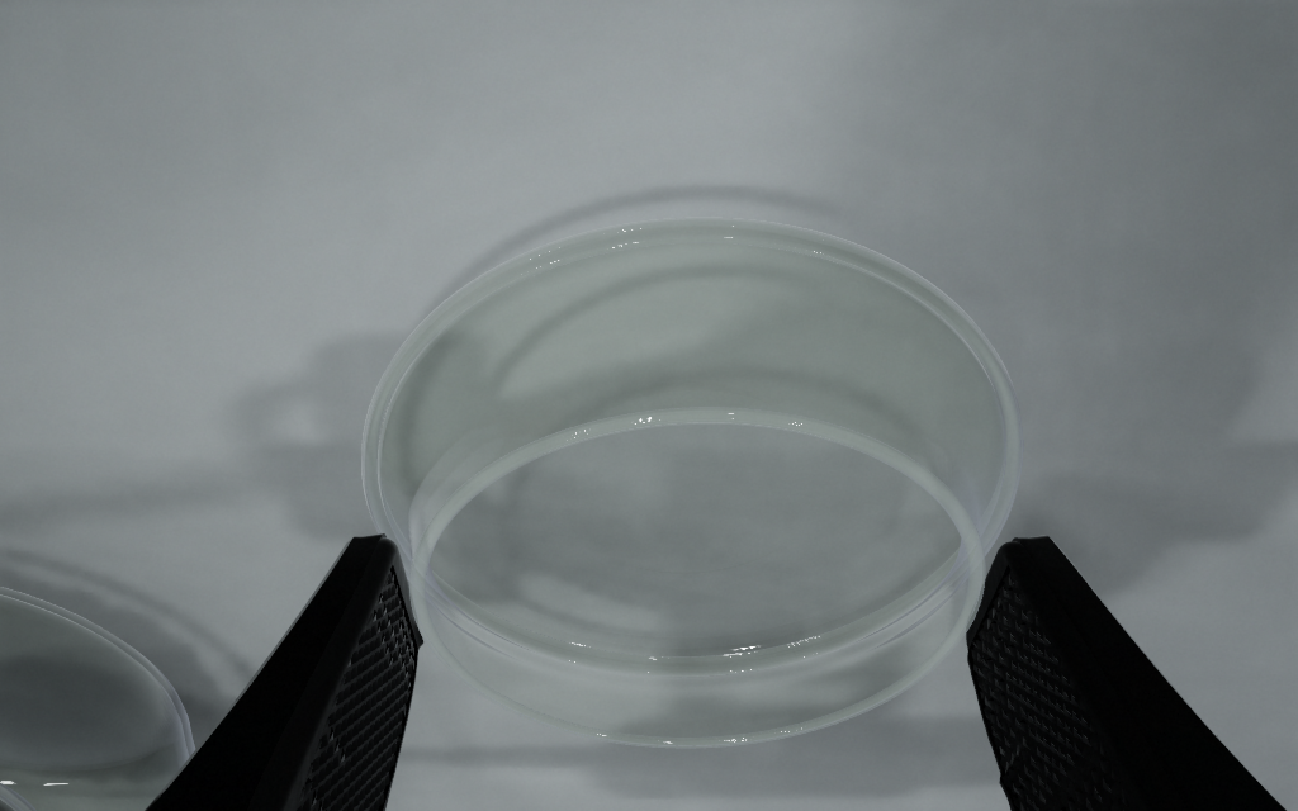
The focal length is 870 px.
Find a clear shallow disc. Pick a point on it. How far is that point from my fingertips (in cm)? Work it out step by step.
Where the fingertips would meet: at (692, 586), depth: about 11.4 cm
Clear shallow disc: at (600, 499), depth: about 12.6 cm
Ahead = object depth - fingertip depth = 12.6 - 11.4 = 1.2 cm
Right of the fingertips: about -1.3 cm
Down from the fingertips: about -1.0 cm
Straight-line distance = sqrt(ahead^2 + right^2 + down^2) = sqrt(1.2^2 + (-1.3)^2 + (-1.0)^2) = 2.0 cm
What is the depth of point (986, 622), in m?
0.110
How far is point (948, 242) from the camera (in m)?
0.105
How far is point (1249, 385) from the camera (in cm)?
11.9
